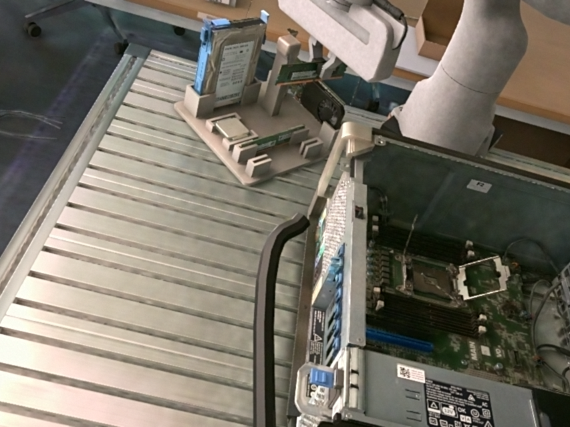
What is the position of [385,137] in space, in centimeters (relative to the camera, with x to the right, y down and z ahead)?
(13.0, -9.9, 76.2)

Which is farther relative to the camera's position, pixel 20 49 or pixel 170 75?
pixel 20 49

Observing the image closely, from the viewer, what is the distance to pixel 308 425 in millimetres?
579

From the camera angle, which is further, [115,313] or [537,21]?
[537,21]

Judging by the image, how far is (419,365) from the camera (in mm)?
530

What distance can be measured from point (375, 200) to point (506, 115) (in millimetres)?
850

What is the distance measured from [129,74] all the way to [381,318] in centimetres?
60.2

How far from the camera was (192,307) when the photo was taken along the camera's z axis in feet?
2.34

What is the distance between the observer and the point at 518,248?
87.8cm

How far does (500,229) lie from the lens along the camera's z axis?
2.805 ft

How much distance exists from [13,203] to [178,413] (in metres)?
1.41

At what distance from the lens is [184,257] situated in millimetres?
776

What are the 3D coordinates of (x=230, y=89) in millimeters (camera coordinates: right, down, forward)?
(-90, -206, 975)

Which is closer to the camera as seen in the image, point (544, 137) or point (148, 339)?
point (148, 339)

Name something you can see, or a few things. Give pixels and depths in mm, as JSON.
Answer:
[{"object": "hard drive", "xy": [228, 64], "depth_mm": 930}, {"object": "silver cpu", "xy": [226, 127], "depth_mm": 936}, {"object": "green ram stick", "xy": [278, 137], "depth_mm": 945}]

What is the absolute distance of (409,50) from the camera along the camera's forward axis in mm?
1491

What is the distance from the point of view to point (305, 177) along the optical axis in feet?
3.08

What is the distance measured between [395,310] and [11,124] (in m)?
1.74
